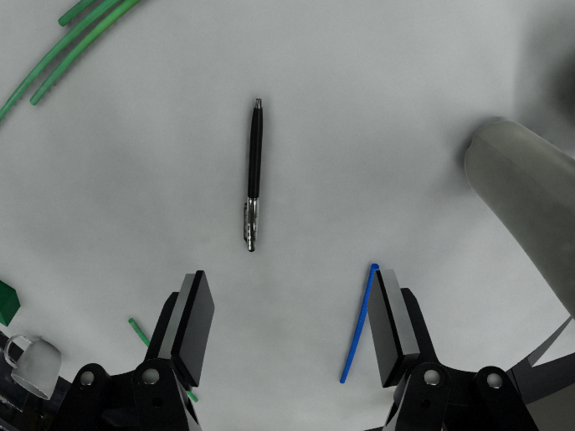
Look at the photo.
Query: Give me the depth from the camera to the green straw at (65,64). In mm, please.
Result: Approx. 177 millimeters
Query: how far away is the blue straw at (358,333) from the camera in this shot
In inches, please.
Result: Approx. 13.4 inches
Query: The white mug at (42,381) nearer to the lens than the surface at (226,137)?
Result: Nope
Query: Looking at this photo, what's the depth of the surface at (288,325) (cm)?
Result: Approx. 34.6 centimeters
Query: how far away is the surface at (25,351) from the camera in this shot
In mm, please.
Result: Approx. 395 millimeters
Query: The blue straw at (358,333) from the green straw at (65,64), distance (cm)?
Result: Approx. 39.4 centimeters
